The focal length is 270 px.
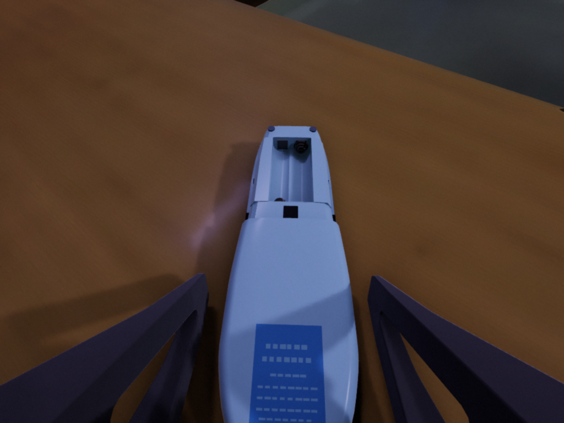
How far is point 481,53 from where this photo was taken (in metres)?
1.13

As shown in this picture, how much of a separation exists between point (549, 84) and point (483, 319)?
4.465ft

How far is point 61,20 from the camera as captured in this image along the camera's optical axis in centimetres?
29.1

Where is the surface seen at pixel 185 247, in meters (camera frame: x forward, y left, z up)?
(0.139, 0.049, -0.018)

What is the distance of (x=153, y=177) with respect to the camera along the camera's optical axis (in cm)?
16.5

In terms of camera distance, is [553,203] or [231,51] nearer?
[553,203]

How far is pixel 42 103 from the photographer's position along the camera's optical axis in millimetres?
208

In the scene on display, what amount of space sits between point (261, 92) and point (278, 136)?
0.267ft

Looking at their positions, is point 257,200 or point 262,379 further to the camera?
point 257,200

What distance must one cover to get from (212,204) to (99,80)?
0.17 meters

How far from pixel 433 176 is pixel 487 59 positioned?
1.34 meters

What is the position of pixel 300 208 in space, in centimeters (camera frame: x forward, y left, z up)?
(12.6, -0.9, 0.1)

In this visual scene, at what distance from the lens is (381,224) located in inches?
5.73

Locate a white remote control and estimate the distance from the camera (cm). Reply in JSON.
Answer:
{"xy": [308, 360], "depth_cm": 9.4}

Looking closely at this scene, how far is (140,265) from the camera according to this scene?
0.438ft

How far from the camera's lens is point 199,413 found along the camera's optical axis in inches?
3.96

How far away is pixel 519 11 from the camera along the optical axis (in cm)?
135.6
